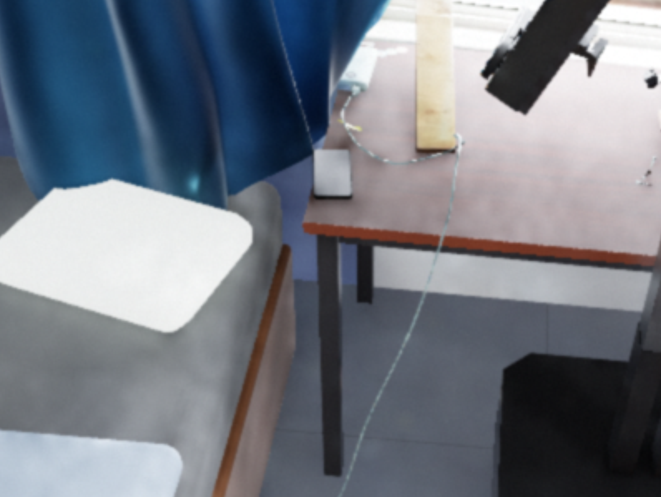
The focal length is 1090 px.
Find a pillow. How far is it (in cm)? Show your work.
Location: (137, 235)
Endpoints: (21, 219), (222, 279)
Apparent size = √((222 − 21)² + (279 − 219)²) = 210 px
True size ≈ 40.5 cm
Depth = focal length × true size ÷ apparent size = 1090 × 40.5 ÷ 210 = 210.2 cm
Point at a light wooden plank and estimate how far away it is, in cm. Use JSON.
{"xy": [440, 35], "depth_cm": 227.6}
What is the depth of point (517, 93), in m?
1.828
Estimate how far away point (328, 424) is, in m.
2.385
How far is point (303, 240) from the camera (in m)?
2.887
